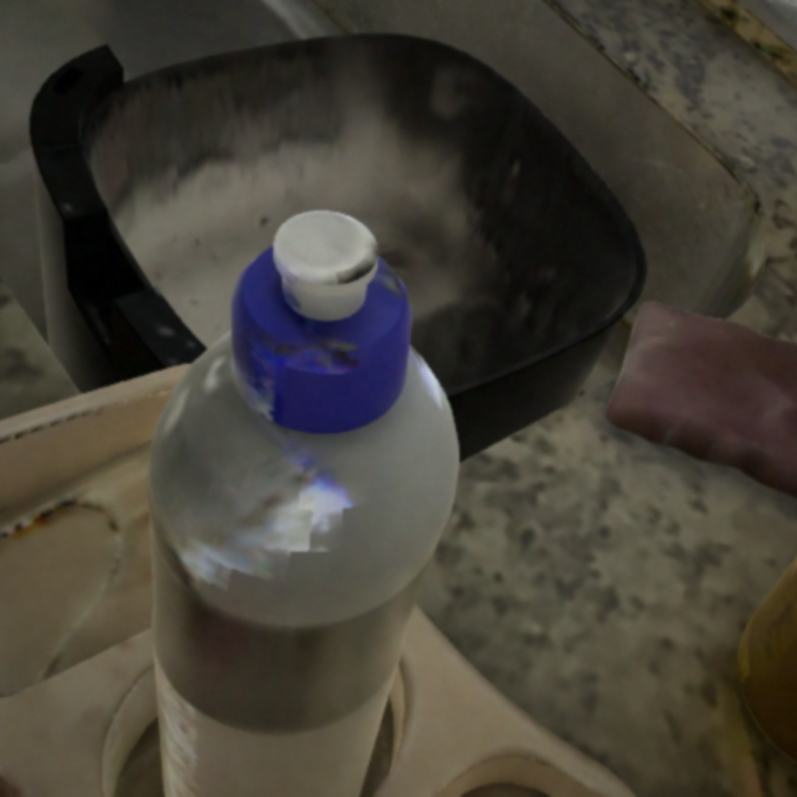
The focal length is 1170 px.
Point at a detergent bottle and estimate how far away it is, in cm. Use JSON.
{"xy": [286, 517], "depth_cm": 19.0}
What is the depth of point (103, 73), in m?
0.527
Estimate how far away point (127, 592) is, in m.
0.366
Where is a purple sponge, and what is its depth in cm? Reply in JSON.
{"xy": [733, 421], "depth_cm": 44.8}
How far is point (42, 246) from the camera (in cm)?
52.4
